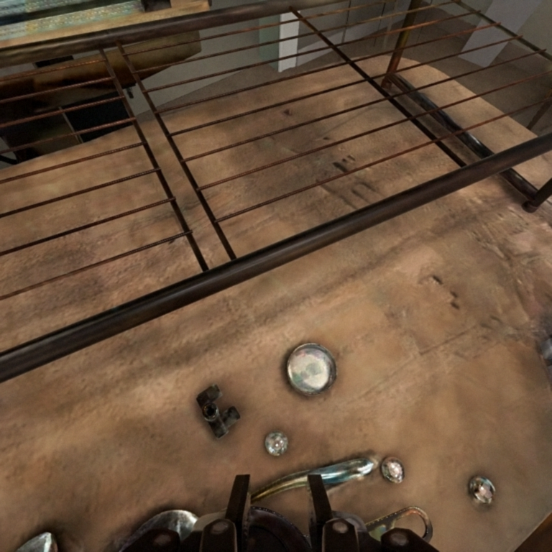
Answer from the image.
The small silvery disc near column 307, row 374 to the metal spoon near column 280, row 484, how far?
8.8 cm.
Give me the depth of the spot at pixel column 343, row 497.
25.9 cm.
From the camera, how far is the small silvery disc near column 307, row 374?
30.0 cm.
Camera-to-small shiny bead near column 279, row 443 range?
26.7 cm.
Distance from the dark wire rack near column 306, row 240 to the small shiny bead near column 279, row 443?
17.1 cm.
